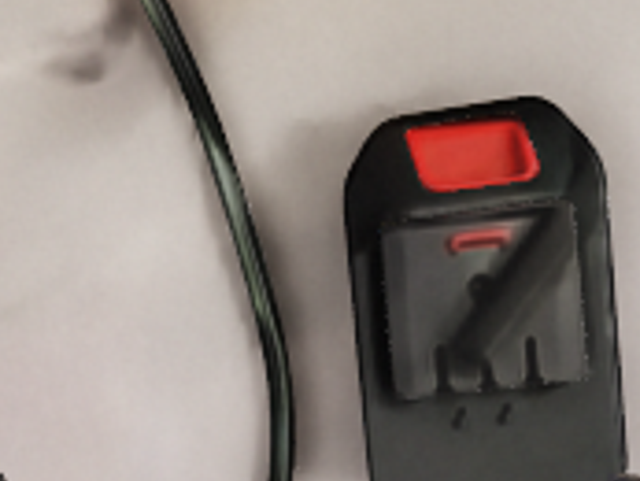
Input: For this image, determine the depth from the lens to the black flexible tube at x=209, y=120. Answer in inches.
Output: 13.3 inches
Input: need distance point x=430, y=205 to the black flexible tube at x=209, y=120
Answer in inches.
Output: 3.1 inches
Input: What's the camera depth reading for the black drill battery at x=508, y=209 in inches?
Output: 11.5 inches
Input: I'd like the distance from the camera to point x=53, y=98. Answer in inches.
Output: 13.8 inches
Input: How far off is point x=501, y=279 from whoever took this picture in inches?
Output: 11.5 inches
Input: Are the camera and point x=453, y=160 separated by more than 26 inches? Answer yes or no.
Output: no
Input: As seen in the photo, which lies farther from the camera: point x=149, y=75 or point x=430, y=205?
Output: point x=149, y=75
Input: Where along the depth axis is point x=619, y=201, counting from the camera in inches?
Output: 12.9 inches
